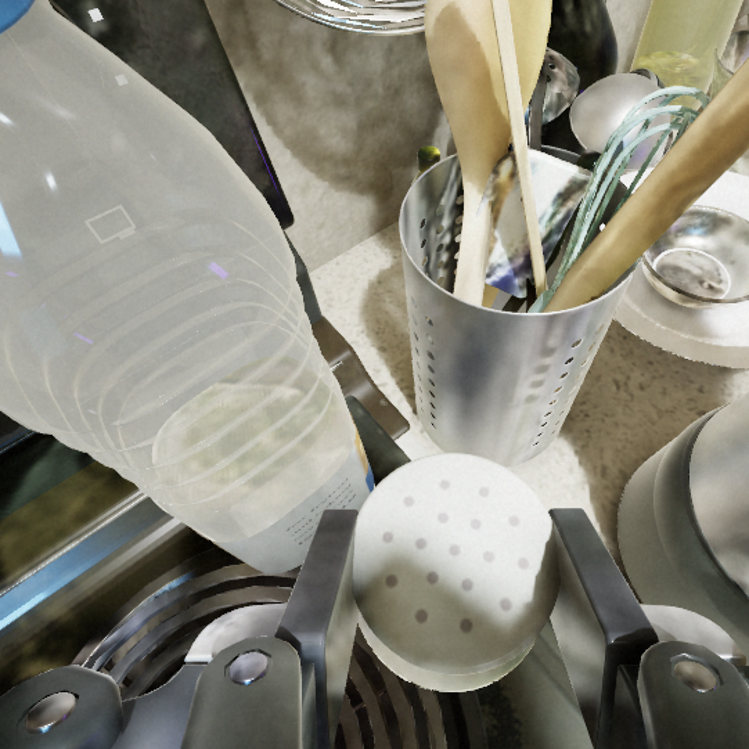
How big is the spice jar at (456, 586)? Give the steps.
Real span ~ 4.8 cm
Edge pixels: (456, 453), (456, 691)
Span in pixels = 691 - 453 = 238 px
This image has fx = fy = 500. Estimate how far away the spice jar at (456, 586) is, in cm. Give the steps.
Distance = focal length * real span / span in pixels = 500 * 4.8 / 238 = 10.1 cm
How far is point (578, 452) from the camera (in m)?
0.378
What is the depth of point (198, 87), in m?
0.186
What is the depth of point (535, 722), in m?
0.254
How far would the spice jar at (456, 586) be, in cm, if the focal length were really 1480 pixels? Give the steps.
Distance = focal length * real span / span in pixels = 1480 * 4.8 / 238 = 29.8 cm
